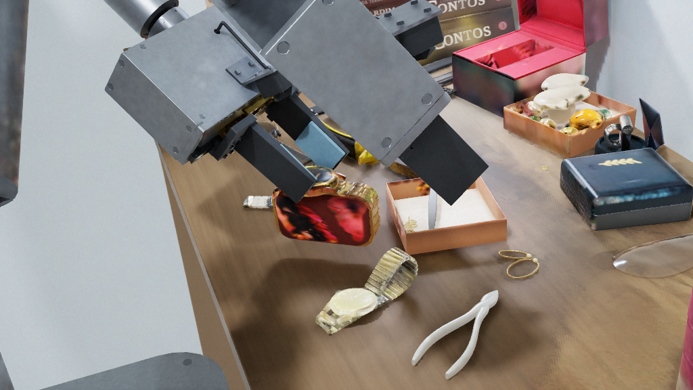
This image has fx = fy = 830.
Is the gold stretch band watch at (344, 305) nearer the camera than the point at (561, 114) is? Reply YES or NO.
YES.
Is the dark blue jewellery box at (599, 190) nearer the camera than the white nippers at (438, 334) is? Reply YES or NO.
NO.
Is the clear plastic strip at (664, 250) nearer the camera than the round black holder at (608, 143) is? Reply YES or NO.
YES.
Is the point at (358, 11) nearer the camera than the point at (256, 76) is? Reply YES or NO.
YES.
Is the point at (484, 207) nearer the camera than the point at (308, 27) is? Reply YES or NO.
NO.
Is the point at (191, 162) nearer the camera than the point at (333, 78) is? Reply YES or NO.
NO.
Straight-line distance, the point at (561, 114) to the round black holder at (608, 143)? No need to be exact. Spell it out.
Eight centimetres.
